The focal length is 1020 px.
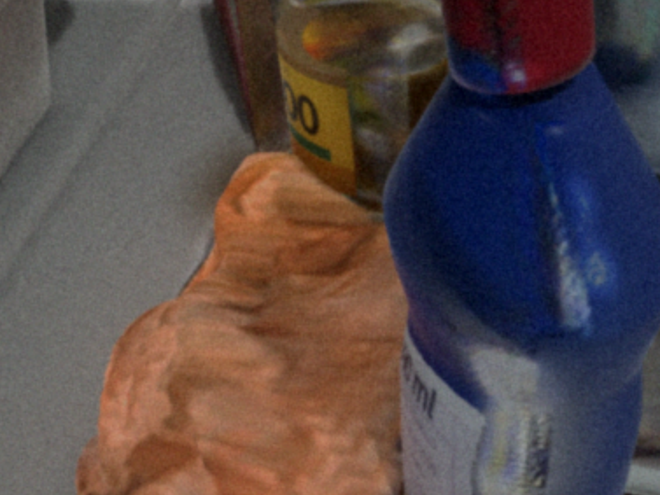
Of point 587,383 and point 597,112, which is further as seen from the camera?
point 587,383

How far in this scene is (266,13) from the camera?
54.6 cm

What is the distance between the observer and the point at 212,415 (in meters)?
0.38

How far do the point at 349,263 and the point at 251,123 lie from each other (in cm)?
19.0

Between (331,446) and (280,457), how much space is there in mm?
19

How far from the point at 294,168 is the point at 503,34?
0.986 ft

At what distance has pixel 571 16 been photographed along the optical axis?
21.3cm

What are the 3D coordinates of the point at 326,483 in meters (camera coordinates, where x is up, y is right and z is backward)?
(-0.086, -0.001, -0.376)

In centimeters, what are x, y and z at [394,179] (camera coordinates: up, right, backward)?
(1.8, 1.7, -26.9)

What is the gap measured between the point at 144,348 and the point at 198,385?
0.04 metres

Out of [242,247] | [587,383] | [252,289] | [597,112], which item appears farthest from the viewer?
[242,247]

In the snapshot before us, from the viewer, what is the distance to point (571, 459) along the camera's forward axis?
28.4 cm

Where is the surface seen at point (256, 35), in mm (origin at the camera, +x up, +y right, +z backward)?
(115, -40, -554)

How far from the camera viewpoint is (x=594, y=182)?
0.23 m

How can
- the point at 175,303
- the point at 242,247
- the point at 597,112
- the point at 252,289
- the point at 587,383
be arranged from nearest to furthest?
the point at 597,112, the point at 587,383, the point at 175,303, the point at 252,289, the point at 242,247

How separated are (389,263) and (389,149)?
0.06 metres

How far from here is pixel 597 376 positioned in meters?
0.26

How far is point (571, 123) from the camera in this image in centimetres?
22.6

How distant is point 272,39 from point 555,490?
1.101 feet

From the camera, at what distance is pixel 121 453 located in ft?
1.28

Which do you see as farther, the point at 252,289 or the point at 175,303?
the point at 252,289

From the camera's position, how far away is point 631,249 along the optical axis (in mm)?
239

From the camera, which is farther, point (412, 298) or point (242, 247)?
point (242, 247)
